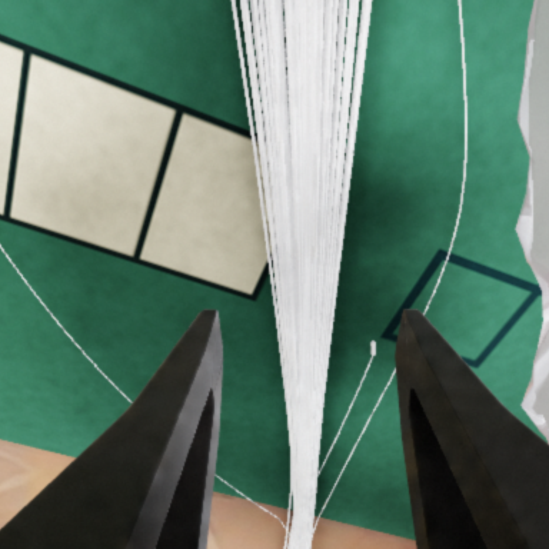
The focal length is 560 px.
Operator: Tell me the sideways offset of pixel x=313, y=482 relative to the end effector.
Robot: Right: 0.3 cm.
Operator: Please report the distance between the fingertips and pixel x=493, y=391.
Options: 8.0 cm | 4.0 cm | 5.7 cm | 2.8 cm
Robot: 8.0 cm
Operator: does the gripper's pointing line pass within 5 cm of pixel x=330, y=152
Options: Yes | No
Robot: Yes
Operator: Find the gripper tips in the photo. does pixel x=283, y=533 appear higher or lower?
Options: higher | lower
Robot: lower
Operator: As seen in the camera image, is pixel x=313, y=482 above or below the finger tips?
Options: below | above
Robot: below
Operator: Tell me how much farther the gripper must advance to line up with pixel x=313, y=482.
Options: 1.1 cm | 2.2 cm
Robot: 1.1 cm
